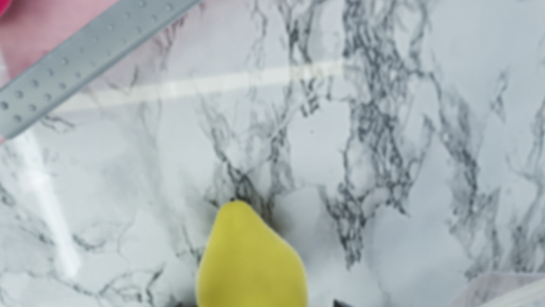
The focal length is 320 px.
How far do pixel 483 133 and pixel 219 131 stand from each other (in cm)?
17.9

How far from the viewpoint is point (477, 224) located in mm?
252

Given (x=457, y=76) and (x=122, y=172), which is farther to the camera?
(x=457, y=76)

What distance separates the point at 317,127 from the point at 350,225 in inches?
3.04

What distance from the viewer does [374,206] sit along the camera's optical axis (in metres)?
0.23

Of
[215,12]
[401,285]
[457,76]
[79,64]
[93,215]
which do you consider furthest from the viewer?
[401,285]

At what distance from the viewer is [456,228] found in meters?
0.25

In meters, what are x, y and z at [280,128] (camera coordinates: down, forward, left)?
(-0.015, 0.196, -0.005)

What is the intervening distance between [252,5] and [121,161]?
0.12 meters

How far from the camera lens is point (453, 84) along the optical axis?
0.21 meters

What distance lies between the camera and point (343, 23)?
0.18 meters

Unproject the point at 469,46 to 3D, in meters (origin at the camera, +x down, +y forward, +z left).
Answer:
(-0.066, 0.204, -0.122)

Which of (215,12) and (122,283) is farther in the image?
(122,283)

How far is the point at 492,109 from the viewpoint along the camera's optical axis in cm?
22.2

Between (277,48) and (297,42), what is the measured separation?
0.46 inches

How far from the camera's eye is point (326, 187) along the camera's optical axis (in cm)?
21.5

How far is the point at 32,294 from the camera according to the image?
197 mm
